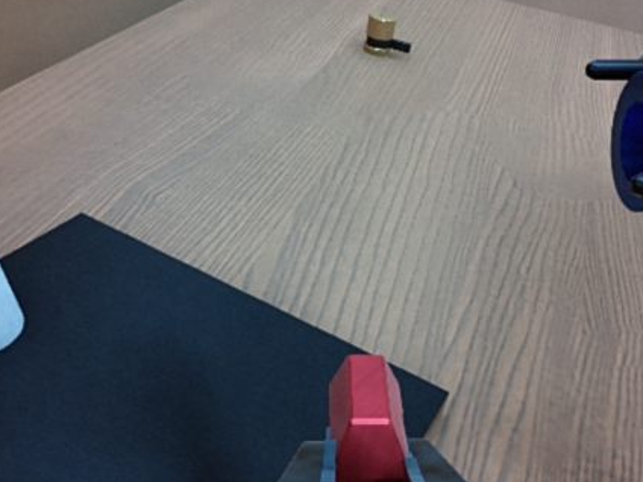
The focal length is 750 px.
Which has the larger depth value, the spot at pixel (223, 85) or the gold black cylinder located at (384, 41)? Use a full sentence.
Of the two, the spot at pixel (223, 85) and the gold black cylinder located at (384, 41), the farther is the gold black cylinder located at (384, 41).
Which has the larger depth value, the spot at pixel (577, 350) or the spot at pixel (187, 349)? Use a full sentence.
Of the two, the spot at pixel (577, 350) and the spot at pixel (187, 349), the farther is the spot at pixel (577, 350).
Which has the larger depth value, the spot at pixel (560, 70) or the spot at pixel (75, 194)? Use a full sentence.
Of the two, the spot at pixel (560, 70) and the spot at pixel (75, 194), the farther is the spot at pixel (560, 70).
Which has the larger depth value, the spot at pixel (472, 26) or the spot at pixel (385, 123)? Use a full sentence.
Of the two, the spot at pixel (472, 26) and the spot at pixel (385, 123), the farther is the spot at pixel (472, 26).
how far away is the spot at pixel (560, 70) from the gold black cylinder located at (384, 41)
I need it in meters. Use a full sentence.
The spot at pixel (560, 70) lies at a distance from the gold black cylinder located at (384, 41) of about 0.204 m.
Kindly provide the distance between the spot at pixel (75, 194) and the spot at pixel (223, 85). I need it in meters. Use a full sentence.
The segment joining the spot at pixel (75, 194) and the spot at pixel (223, 85) has a length of 0.208 m.
